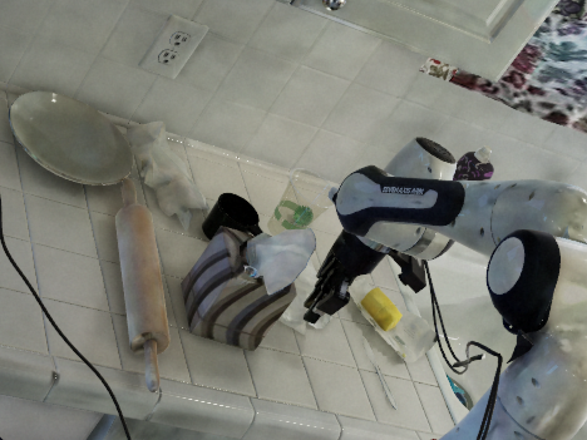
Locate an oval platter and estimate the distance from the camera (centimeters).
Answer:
(59, 146), 228.9 centimeters

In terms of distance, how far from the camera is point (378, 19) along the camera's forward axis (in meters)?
2.028

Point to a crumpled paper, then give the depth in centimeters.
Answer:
[174,193], 234.4 centimeters

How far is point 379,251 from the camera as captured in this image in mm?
2136

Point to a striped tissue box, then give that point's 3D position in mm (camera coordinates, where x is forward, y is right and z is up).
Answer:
(228,285), at (2077, -94, -95)

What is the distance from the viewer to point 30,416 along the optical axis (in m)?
1.973

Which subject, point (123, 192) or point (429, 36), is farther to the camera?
point (123, 192)

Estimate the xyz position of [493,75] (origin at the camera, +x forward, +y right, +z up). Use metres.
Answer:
(2.155, 0.300, 0.216)

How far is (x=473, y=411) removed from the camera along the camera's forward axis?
5.607ft

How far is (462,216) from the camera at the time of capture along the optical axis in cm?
183.1

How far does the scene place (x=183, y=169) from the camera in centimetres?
241.6

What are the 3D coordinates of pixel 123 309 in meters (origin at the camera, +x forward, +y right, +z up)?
(2.089, -0.249, -0.130)

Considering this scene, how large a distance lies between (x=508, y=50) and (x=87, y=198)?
0.687 meters

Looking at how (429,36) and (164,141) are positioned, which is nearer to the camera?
(429,36)

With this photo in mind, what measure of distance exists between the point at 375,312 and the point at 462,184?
61.3cm

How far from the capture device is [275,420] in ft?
6.861

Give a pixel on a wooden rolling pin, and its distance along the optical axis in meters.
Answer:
(143, 315), 2.021 meters

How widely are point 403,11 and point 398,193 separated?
0.283 metres

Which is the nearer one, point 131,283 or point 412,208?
point 412,208

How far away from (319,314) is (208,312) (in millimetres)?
197

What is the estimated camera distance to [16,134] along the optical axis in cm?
220.1
